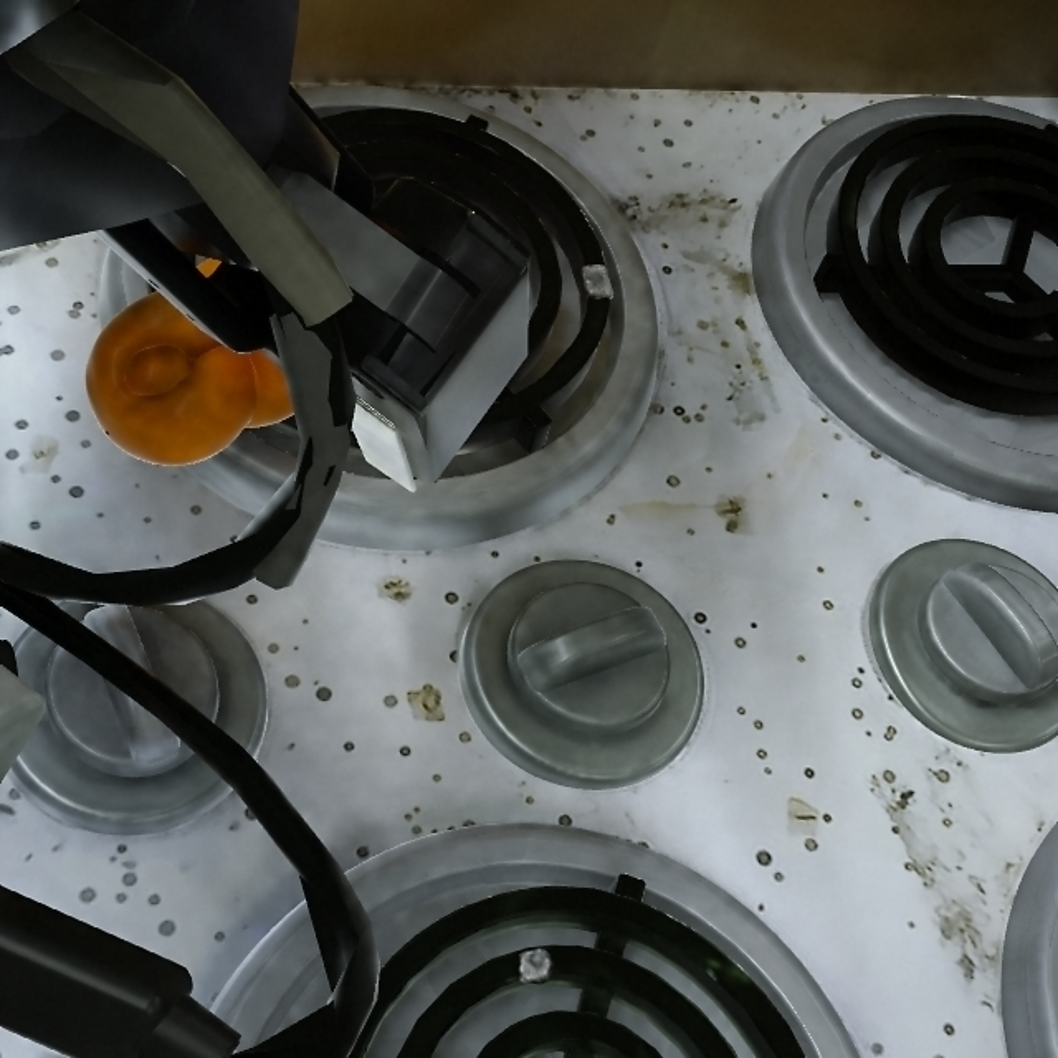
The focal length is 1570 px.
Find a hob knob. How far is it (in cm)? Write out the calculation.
Position in the image: (572, 671)
Endpoints: (515, 620), (664, 694)
Apparent size = sqrt((664 - 515)^2 + (694 - 620)^2) = 166 px
Actual size ≈ 3.5 cm
Distance = focal length * actual size / apparent size = 1570 * 3.5 / 166 = 33.1 cm
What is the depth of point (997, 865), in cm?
33.7
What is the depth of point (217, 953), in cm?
29.7
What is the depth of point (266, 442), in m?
0.34
